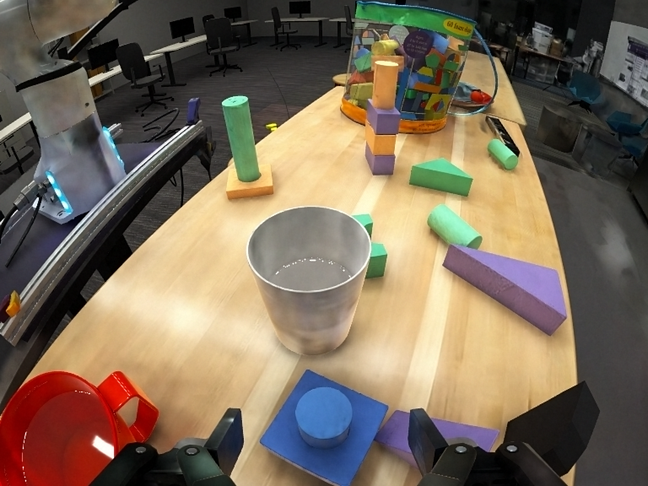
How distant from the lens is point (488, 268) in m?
0.334

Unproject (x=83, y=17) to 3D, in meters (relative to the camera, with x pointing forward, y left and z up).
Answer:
(0.273, 0.333, 0.312)

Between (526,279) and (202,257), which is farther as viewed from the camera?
(202,257)

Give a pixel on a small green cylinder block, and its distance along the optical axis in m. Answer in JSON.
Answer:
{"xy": [467, 236], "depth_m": 0.377}

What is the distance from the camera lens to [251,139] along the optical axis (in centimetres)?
45.4

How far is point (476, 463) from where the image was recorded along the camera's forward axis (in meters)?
0.085

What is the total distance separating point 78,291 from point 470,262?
527mm

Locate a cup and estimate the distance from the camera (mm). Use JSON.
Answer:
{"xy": [315, 313], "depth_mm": 234}

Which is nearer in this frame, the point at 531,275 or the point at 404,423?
the point at 404,423

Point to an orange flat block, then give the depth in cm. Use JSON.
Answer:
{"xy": [233, 191], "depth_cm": 48.3}

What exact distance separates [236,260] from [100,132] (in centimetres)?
32.6

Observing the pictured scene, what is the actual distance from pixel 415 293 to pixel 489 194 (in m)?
0.282

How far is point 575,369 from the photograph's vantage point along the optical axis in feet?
0.873

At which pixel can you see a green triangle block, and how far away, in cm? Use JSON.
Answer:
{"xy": [438, 179], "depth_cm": 50.1}

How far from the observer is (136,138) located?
2.273 ft

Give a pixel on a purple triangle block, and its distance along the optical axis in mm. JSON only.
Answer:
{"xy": [516, 287], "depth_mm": 315}

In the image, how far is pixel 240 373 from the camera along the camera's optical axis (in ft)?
0.937

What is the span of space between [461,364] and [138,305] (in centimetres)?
37.2

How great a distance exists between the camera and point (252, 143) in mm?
459

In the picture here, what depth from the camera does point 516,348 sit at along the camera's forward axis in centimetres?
29.7

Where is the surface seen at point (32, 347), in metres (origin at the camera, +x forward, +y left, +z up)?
(0.271, 0.371, -0.133)

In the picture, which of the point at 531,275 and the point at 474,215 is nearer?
the point at 531,275
